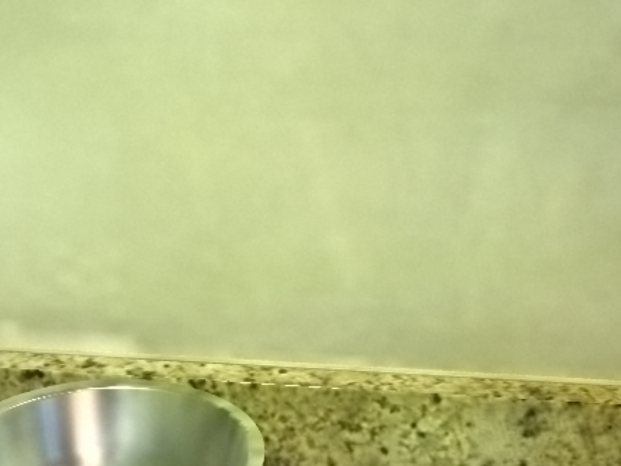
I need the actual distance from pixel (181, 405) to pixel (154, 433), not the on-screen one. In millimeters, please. A string stretched from pixel (181, 405) to pixel (154, 433) would measure 20 mm.
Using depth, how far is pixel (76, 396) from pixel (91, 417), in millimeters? The straight-line distance between pixel (76, 396) and pixel (91, 417) is 12 mm.
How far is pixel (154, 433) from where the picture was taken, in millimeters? Pixel (154, 433) sits 731 mm from the camera.
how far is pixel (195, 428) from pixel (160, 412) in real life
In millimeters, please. A string stretched from pixel (160, 412) to pixel (195, 428) would measure 20 mm.
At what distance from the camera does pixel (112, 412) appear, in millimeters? From the viewpoint of this photo, pixel (112, 412) is 733 mm away.
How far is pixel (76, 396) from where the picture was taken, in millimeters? From the lens, pixel (76, 396) is about 730 mm away.
